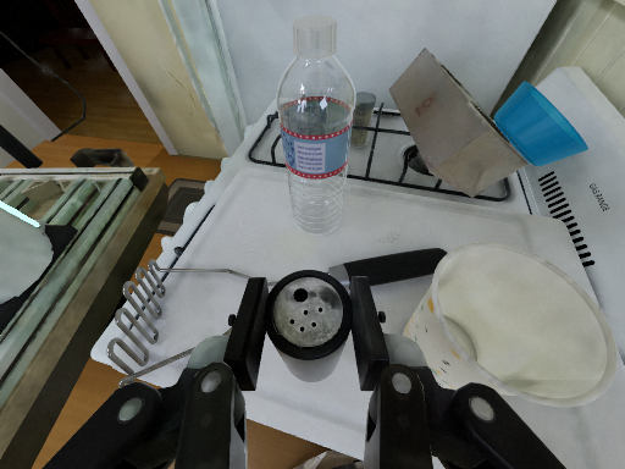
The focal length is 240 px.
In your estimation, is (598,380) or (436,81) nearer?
(598,380)

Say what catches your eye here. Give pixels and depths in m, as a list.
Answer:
- clear plastic water bottle [299,105]: 0.168 m
- potato masher [144,351]: 0.208 m
- patterned white cup [520,346]: 0.169 m
- pale vertical panel [213,84]: 0.638 m
- blue plastic container [537,132]: 0.294 m

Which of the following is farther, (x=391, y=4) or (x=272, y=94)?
(x=272, y=94)

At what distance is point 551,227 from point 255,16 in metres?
0.649

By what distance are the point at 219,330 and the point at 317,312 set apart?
0.571 feet

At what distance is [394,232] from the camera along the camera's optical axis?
296mm

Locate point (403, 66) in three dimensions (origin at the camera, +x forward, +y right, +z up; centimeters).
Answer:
(51.9, 19.6, 36.2)

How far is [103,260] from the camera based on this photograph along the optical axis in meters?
0.429

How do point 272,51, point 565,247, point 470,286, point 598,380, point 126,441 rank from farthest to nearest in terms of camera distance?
point 272,51 → point 565,247 → point 470,286 → point 598,380 → point 126,441

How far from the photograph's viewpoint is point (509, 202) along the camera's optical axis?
1.235ft

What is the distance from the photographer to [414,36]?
47.5 centimetres

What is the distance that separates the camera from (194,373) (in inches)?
2.86

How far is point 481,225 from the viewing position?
299mm

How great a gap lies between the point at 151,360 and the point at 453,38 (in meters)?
0.692

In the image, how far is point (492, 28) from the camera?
0.442 meters

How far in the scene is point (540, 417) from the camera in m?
0.189

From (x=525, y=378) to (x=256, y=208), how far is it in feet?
0.981

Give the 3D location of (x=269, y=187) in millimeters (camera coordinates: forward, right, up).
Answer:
(348, -63, 68)
